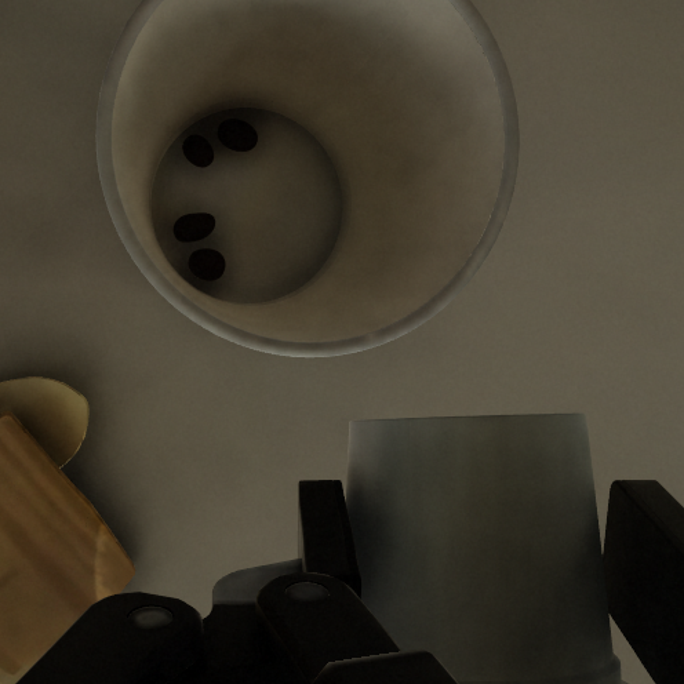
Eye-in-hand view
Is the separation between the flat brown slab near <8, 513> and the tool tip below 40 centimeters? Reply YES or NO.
YES
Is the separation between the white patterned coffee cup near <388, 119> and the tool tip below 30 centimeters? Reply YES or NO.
YES
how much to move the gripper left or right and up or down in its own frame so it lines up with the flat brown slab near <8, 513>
10.9 centimeters to the left / 5.2 centimeters down
